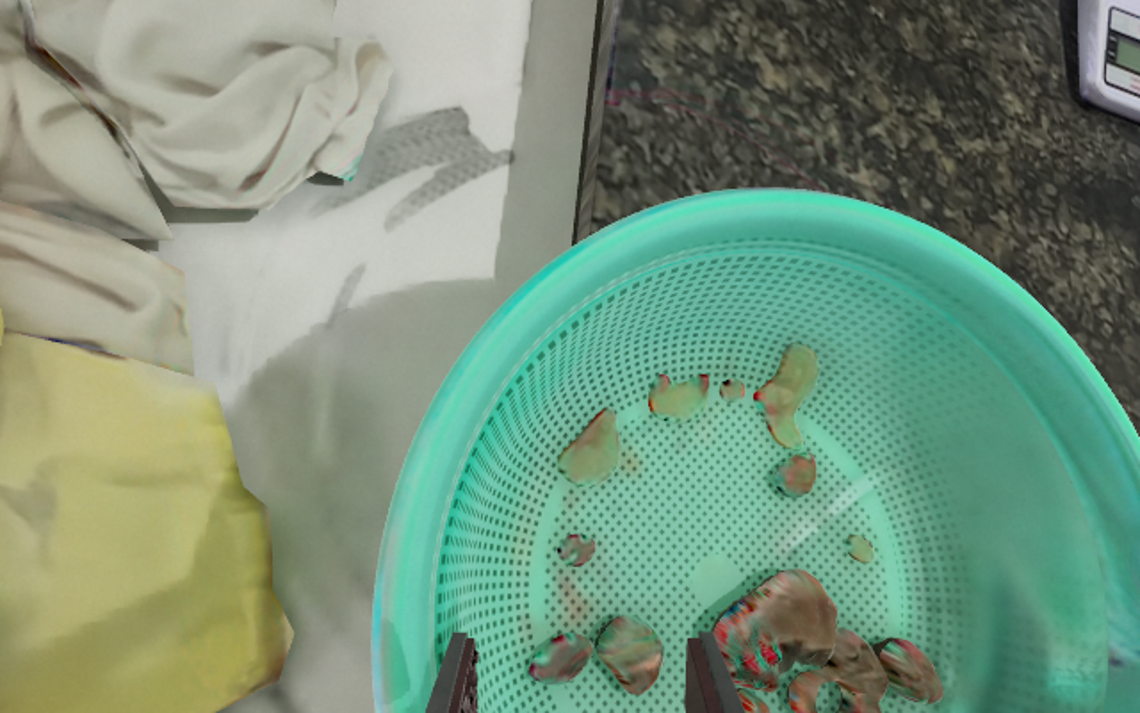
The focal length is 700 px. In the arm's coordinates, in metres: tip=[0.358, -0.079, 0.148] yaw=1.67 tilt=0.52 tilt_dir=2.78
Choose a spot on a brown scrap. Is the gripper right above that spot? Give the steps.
Brown scrap: at (781, 639)
Spot straight below the gripper: (505, 617)
Offset right in the image ≈ 0.119 m
Offset up in the image ≈ -0.011 m
Image right, in the arm's axes = (cos(yaw), sin(yaw)) = (cos(1.67), sin(1.67)) = (-0.099, 0.995)
Image up, in the arm's axes = (-sin(yaw), cos(yaw)) = (-0.995, -0.099)
Move = offset right × image right + offset up × image up = 0.119 × (-0.099, 0.995) + (-0.011) × (-0.995, -0.099) = (-0.001, 0.119) m
Target = tip + move = (0.358, -0.079) + (-0.001, 0.119) = (0.357, 0.040) m
Length of the move = √((-0.001)² + 0.119²) = 0.119 m
Lined up (within 0.02 m)? 0.119 ≥ 0.02, so no
